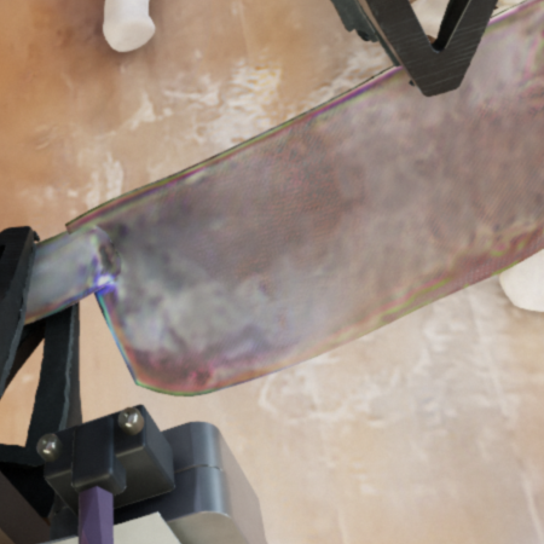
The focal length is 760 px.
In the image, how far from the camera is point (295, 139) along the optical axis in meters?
0.246

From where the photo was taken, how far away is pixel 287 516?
36.0 centimetres

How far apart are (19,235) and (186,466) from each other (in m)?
0.106

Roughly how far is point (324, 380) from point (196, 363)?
3.72 inches

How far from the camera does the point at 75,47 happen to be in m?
0.437

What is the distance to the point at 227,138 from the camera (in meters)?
0.409

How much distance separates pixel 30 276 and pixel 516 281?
0.724 ft

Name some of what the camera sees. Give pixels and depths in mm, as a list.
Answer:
- dark cleaver [412, 201]: 279 mm

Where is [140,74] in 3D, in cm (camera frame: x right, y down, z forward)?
(-7.7, -11.6, 42.6)

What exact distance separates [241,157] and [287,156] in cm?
1.6

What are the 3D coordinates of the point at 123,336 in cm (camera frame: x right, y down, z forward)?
(-5.4, 2.2, 27.6)

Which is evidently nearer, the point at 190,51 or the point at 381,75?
the point at 381,75

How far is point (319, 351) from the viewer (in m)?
0.312

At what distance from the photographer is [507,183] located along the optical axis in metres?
0.288

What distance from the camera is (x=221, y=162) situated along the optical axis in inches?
9.56

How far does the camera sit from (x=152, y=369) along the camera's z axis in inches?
11.41
